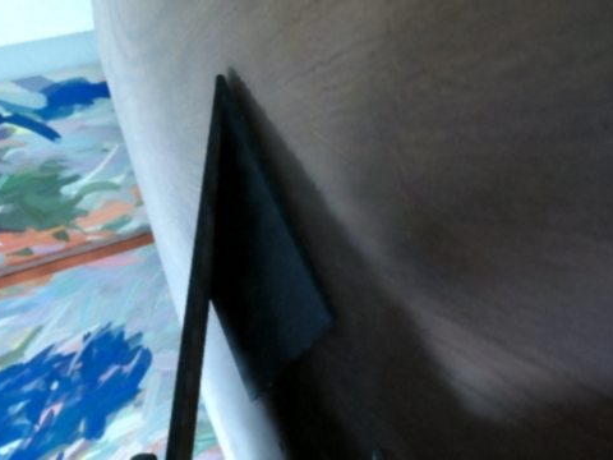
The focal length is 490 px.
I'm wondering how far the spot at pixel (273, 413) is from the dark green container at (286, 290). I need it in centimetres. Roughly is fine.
13

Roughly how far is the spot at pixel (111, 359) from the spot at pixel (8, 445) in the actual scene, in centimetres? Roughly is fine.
26

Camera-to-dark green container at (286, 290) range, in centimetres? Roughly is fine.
14

